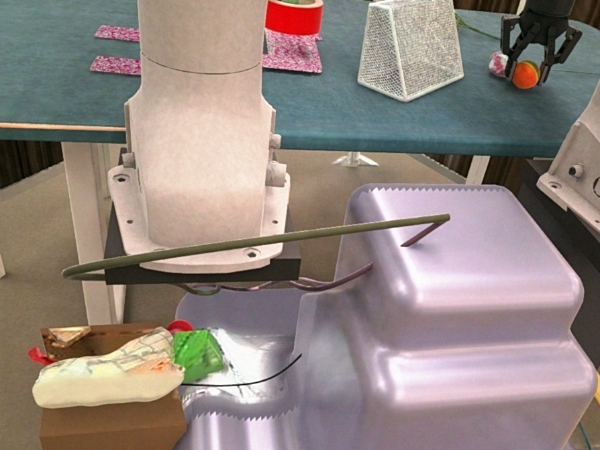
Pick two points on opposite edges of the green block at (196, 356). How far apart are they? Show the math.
Real size ≈ 6.9 cm
Endpoints: (187, 331), (204, 375)
Apparent size = √((204 - 187)² + (375 - 331)²) = 47 px
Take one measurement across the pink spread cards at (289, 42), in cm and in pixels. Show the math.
Real size ≈ 8.8 cm
Endpoints: (267, 41), (315, 44)
Apparent size = √((315 - 267)² + (44 - 41)²) = 48 px
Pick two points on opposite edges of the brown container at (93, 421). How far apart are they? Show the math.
Real size ≈ 18.1 cm
Endpoints: (41, 424), (185, 417)
Apparent size = √((185 - 41)² + (424 - 417)²) = 144 px
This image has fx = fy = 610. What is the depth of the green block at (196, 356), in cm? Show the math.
Distance from the camera = focal length × real size / apparent size = 610 × 6.9 / 47 = 89.6 cm
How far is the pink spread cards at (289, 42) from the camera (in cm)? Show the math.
Distance from the camera = focal length × real size / apparent size = 610 × 8.8 / 48 = 111.8 cm
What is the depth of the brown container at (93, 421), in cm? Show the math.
Distance from the camera = focal length × real size / apparent size = 610 × 18.1 / 144 = 76.7 cm
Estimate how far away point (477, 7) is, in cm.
168.0
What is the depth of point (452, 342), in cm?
57.7
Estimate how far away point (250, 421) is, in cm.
86.1
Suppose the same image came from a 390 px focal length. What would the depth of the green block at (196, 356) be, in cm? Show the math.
Distance from the camera = focal length × real size / apparent size = 390 × 6.9 / 47 = 57.3 cm
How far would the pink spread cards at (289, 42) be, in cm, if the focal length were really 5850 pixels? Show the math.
Distance from the camera = focal length × real size / apparent size = 5850 × 8.8 / 48 = 1072.5 cm
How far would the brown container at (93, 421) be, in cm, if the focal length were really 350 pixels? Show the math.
Distance from the camera = focal length × real size / apparent size = 350 × 18.1 / 144 = 44.0 cm
